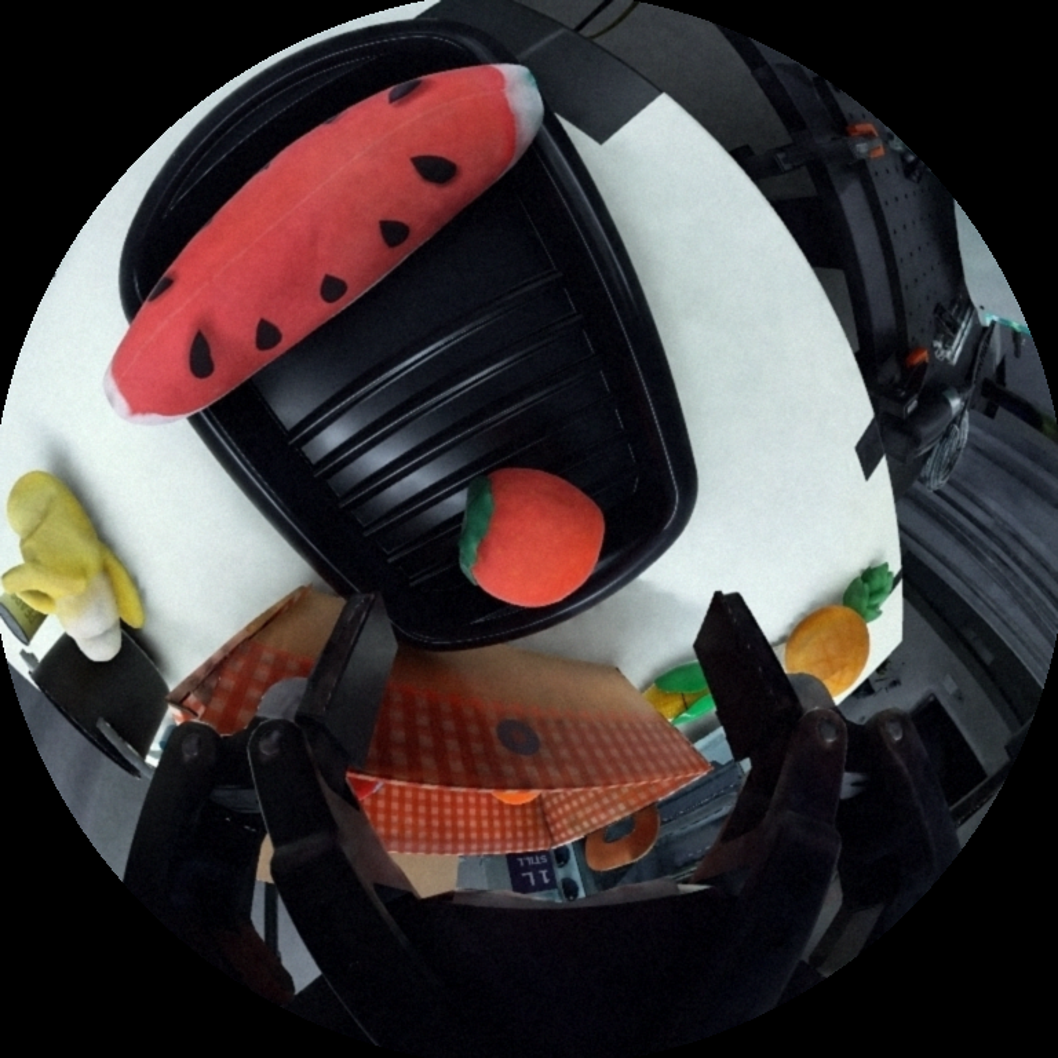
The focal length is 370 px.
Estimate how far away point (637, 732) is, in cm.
18.1
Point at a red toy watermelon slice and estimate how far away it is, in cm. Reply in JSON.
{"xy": [365, 159], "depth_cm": 4.6}
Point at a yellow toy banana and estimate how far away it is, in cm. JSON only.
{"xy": [115, 594], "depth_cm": 11.9}
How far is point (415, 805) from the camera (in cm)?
21.6
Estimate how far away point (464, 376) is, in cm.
12.6
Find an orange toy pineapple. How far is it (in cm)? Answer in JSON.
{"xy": [845, 635], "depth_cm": 24.3}
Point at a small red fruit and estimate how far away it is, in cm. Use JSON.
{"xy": [509, 553], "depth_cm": 11.6}
